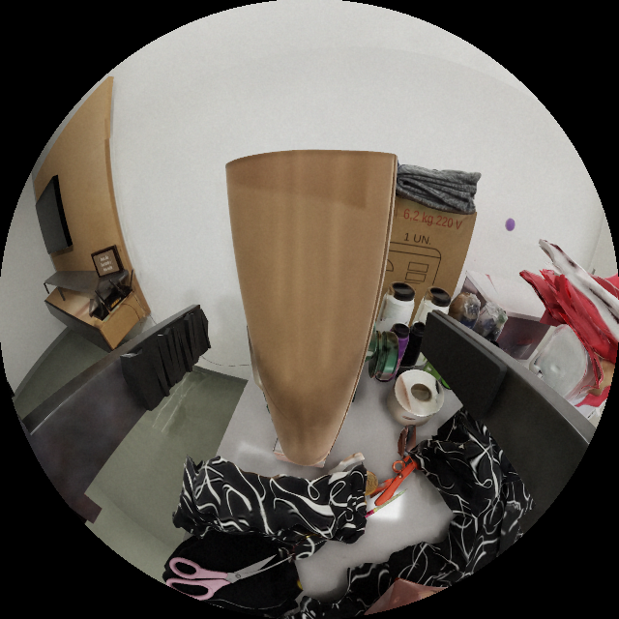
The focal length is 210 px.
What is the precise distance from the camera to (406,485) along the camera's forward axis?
0.236 m

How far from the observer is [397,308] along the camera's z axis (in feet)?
1.200

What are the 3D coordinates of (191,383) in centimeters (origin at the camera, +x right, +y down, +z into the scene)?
(-81.5, 50.9, 125.9)

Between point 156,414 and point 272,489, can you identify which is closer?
point 272,489

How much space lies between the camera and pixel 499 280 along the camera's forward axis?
457mm

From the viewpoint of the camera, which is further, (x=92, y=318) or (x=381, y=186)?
(x=92, y=318)

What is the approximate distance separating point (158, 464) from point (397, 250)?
1476mm

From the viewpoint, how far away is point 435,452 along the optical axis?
233 mm

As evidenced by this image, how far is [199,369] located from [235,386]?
1.003ft

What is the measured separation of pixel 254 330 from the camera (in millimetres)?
102

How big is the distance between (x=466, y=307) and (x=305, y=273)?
15.46 inches

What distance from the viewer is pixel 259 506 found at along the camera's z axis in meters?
0.187

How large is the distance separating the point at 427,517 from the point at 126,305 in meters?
1.424

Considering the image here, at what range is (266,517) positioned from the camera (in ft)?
0.555

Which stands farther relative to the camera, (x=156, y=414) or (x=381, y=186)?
(x=156, y=414)

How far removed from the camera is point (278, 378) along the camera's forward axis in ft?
0.374

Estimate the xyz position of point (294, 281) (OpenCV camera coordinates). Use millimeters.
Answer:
(-5, -10, 74)
